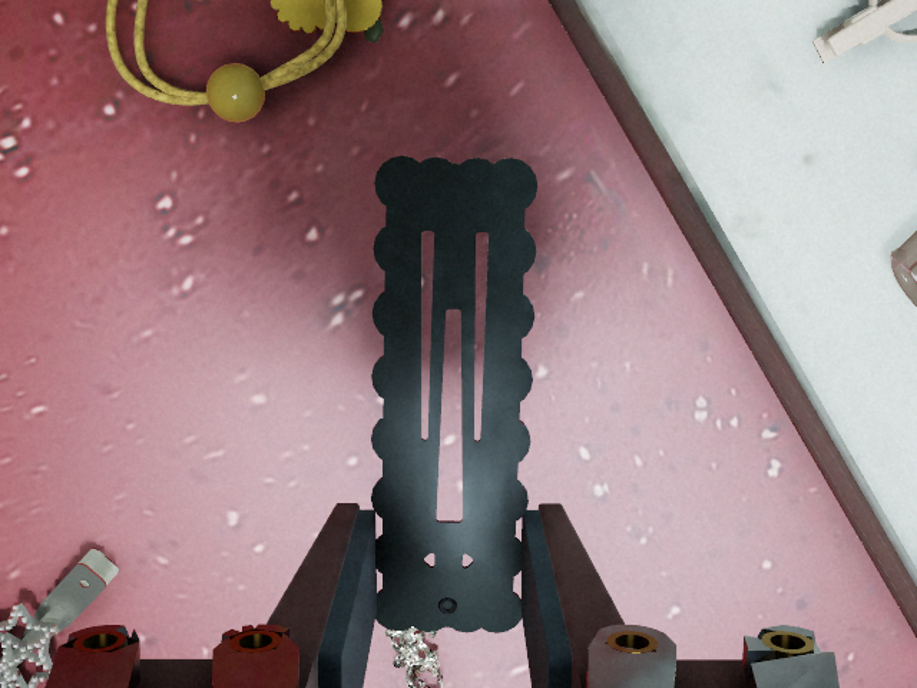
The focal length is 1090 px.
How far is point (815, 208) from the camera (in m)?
0.265
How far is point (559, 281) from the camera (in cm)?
27.0
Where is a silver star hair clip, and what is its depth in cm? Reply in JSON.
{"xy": [78, 581], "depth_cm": 27.5}
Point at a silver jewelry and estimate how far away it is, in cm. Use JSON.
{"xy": [411, 635], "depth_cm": 28.4}
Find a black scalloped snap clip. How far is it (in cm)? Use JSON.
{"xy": [512, 254], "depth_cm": 18.5}
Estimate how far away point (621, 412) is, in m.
0.276
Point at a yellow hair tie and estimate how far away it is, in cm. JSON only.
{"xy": [231, 89], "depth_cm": 24.9}
